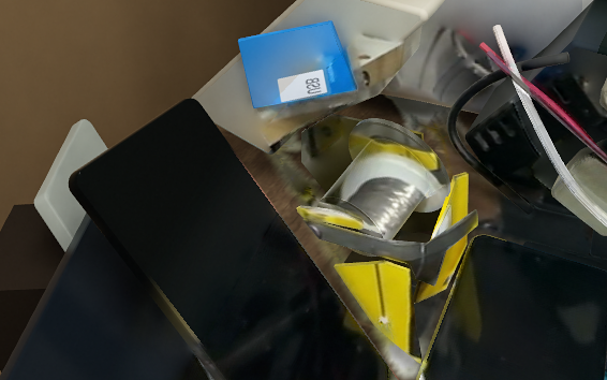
Operator: Distance of the glossy black panel at (236, 265) from camera < 680 millimetres?
A: Yes B: No
Robot: A
Operator: Using depth, how far is the beige package at (317, 44) from the glossy black panel at (236, 265)?
A: 291 millimetres B: 475 millimetres C: 109 millimetres D: 179 millimetres
Robot: D
Operator: Is the camera more than 680 millimetres away from the solder spool at (370, 212)?
A: Yes B: No
Robot: B
Operator: If I'm looking through this camera, how far away is the beige package at (317, 44)?
A: 214 millimetres B: 312 millimetres C: 455 millimetres D: 147 millimetres
Robot: C
